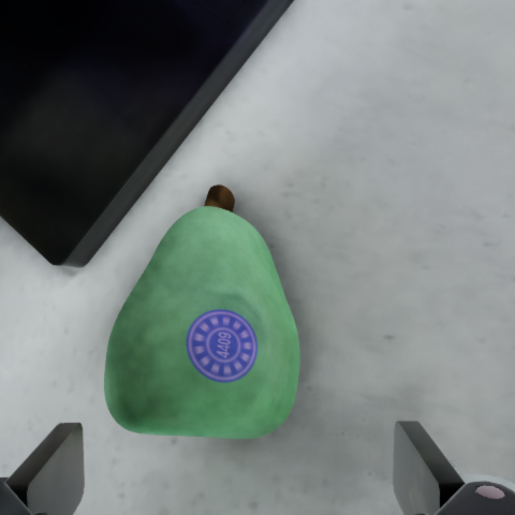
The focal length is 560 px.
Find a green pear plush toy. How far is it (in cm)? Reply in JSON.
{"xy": [205, 271], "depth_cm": 17.0}
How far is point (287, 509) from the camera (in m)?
0.207
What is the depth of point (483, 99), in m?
0.202
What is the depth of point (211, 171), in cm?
22.3
